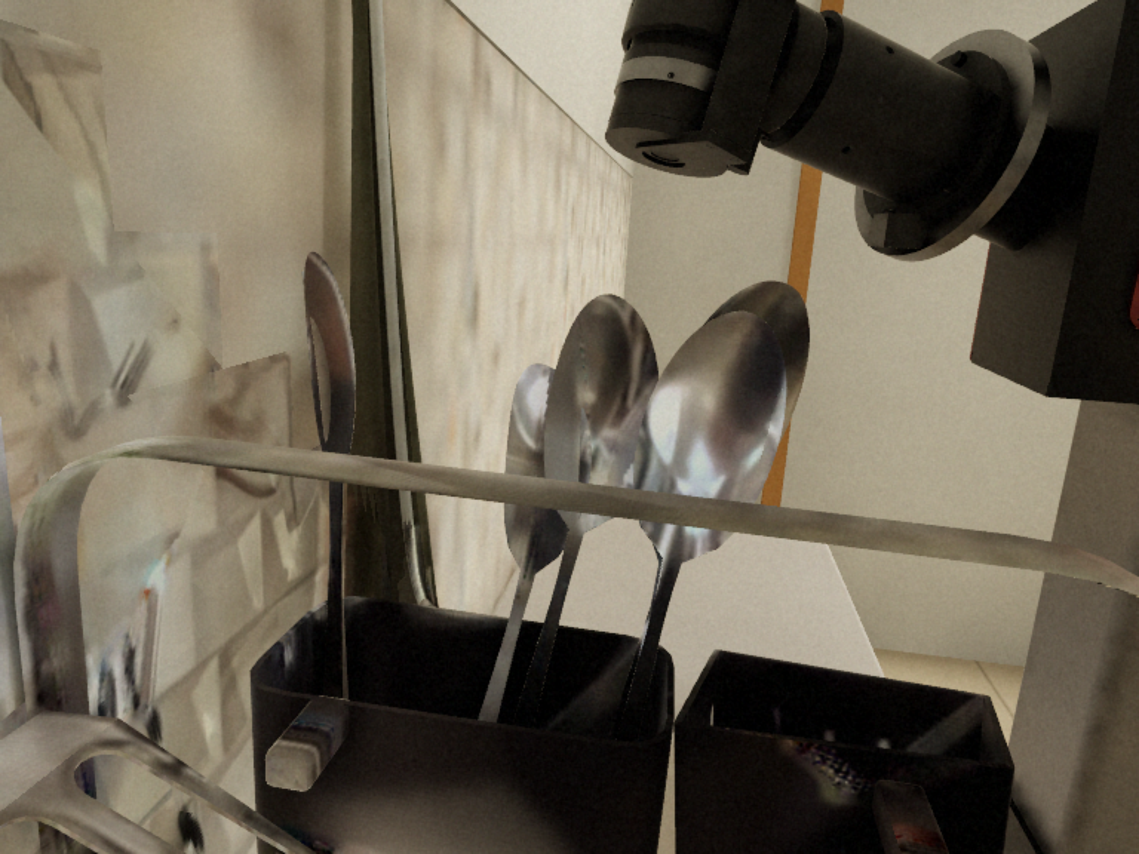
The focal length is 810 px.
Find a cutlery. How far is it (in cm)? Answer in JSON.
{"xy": [712, 417], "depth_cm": 25.5}
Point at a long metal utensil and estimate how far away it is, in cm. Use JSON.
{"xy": [316, 334], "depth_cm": 29.2}
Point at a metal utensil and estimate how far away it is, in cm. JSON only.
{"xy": [318, 277], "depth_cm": 29.9}
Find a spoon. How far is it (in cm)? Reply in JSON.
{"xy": [533, 540], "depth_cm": 27.3}
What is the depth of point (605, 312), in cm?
28.3
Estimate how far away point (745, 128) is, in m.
0.485
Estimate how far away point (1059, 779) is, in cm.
66.8
